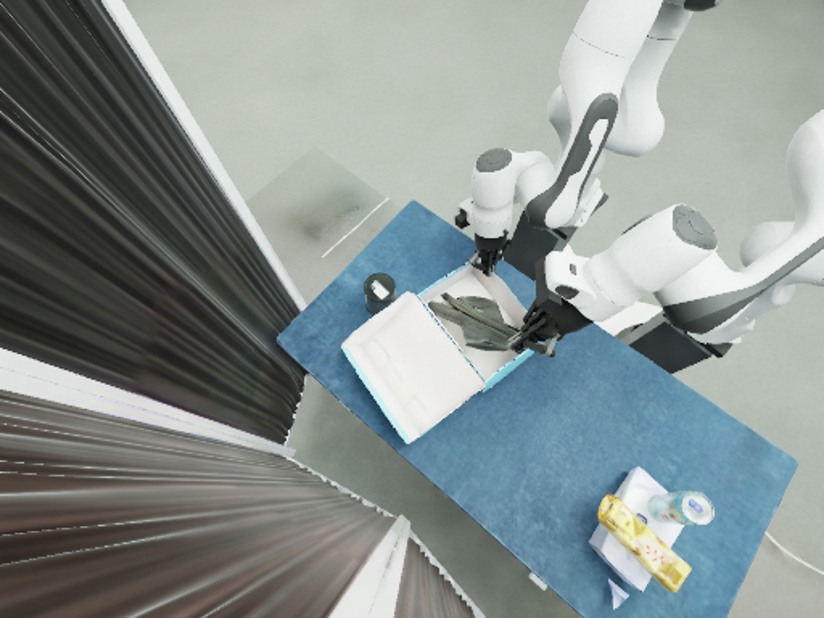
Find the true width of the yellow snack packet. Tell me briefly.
I'd say 0.061 meters.

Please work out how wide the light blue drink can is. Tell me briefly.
Close to 0.062 meters.

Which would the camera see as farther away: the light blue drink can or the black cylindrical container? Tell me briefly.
The black cylindrical container is farther.

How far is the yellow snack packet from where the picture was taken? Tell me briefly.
That's 0.786 meters.

